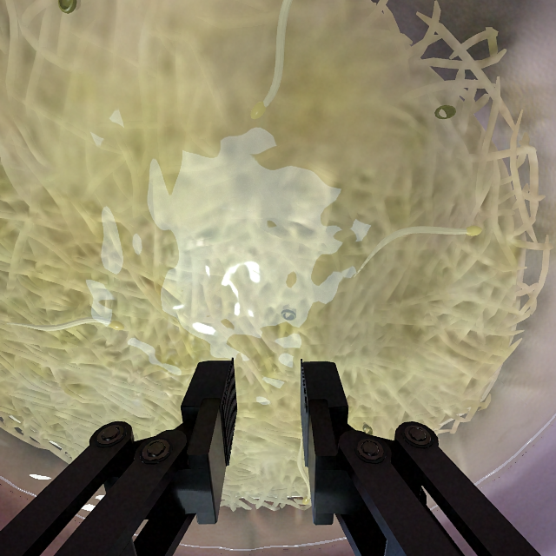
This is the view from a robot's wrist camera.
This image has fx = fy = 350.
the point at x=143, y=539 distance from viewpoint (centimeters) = 6
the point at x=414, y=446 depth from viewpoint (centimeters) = 6
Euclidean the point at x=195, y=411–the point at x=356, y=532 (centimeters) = 4
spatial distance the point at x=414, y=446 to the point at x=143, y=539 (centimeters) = 5
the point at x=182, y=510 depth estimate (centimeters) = 7
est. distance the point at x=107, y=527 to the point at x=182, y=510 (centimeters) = 2
